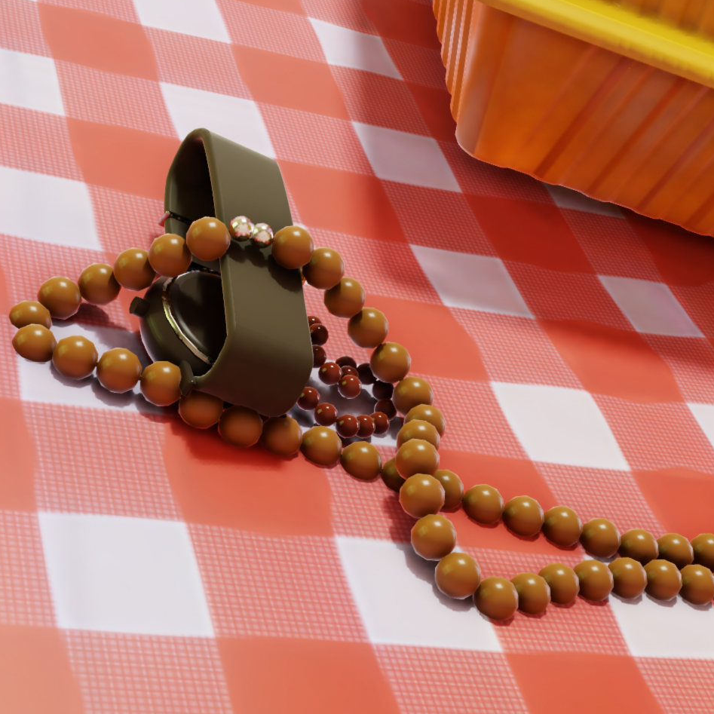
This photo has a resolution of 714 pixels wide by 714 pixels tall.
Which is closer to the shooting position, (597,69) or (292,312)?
(292,312)

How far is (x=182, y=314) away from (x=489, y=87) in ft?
0.421

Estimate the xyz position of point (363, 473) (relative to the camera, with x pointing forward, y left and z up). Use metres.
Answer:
(0.297, -0.001, -0.022)

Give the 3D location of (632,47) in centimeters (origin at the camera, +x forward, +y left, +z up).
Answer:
(36.0, -6.2, 7.0)

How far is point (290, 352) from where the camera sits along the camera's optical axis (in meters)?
0.287

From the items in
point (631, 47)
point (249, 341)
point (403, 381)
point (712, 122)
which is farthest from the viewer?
point (712, 122)

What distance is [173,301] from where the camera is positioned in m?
0.297

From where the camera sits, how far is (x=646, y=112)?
393 mm

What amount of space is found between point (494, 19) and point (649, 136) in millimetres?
53

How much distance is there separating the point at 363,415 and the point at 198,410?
0.036 metres

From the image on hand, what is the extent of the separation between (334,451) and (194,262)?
0.163 ft

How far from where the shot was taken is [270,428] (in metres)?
0.293

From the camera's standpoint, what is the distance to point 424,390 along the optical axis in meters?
0.311

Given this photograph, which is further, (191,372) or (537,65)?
(537,65)

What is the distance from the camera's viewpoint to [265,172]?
0.325 metres

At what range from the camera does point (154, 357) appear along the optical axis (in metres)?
0.294

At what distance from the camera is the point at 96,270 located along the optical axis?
0.986 ft
